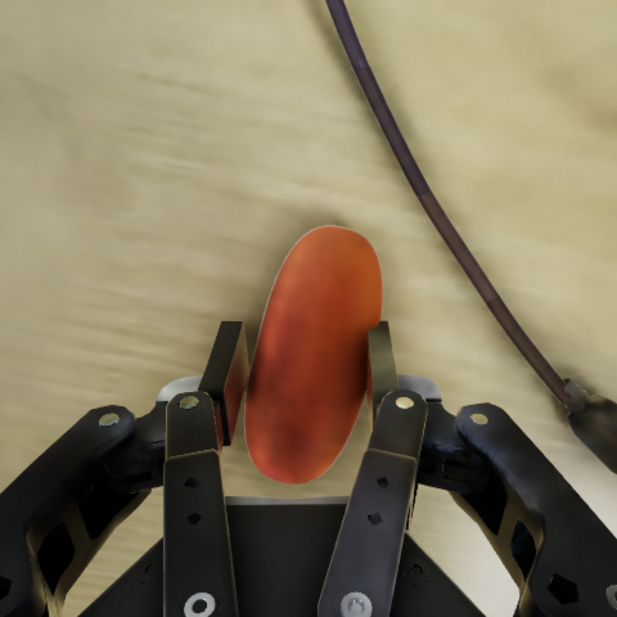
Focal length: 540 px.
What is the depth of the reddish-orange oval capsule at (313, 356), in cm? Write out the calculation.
Actual span ≈ 8.3 cm
Endpoints: (285, 483), (342, 227)
Apparent span = √((342 − 285)² + (483 − 227)²) = 262 px
Depth = focal length × actual span / apparent span = 540 × 8.3 / 262 = 17.1 cm
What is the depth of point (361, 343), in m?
0.172
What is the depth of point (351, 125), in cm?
19.5
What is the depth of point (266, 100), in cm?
19.3
